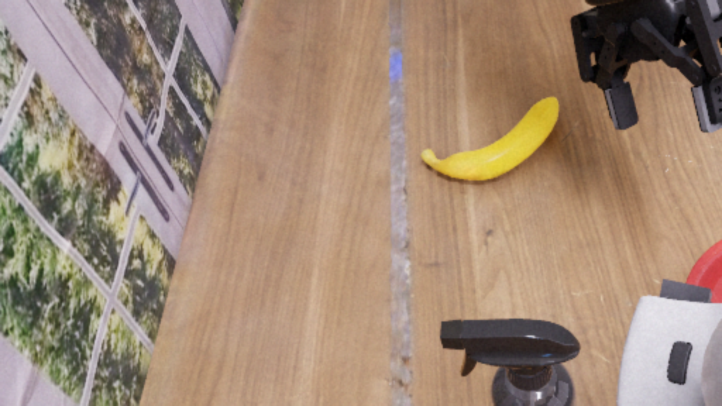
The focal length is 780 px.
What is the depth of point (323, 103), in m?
1.036
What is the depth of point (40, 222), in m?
0.671
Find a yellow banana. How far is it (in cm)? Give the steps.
Location: (499, 151)
Endpoints: (440, 171), (555, 122)
Apparent size = √((555 − 440)² + (171 − 122)²) = 125 px
Real size ≈ 14.1 cm
Depth = focal length × real size / apparent size = 780 × 14.1 / 125 = 88.0 cm
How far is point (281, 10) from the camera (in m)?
1.223
